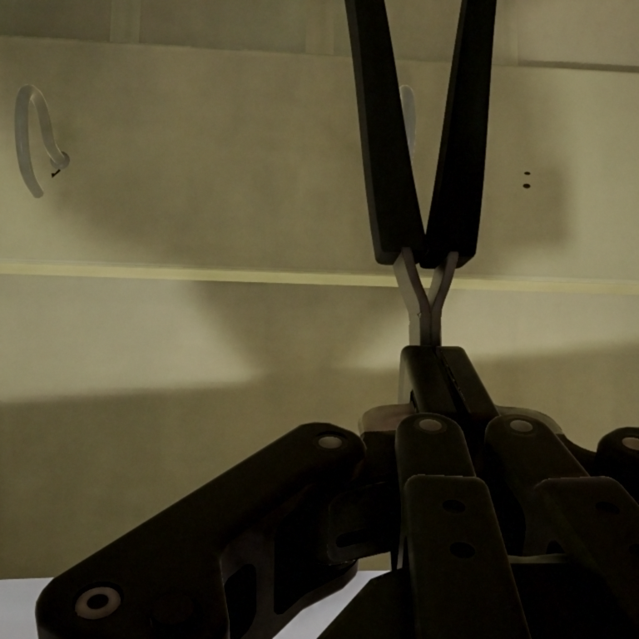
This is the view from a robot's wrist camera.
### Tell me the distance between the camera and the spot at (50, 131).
252mm.

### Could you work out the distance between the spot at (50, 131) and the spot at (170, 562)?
205mm.

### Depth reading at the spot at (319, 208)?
276mm.

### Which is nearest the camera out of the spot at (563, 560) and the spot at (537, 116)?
The spot at (563, 560).

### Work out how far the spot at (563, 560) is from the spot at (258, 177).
207mm.

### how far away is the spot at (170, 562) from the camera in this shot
90mm.

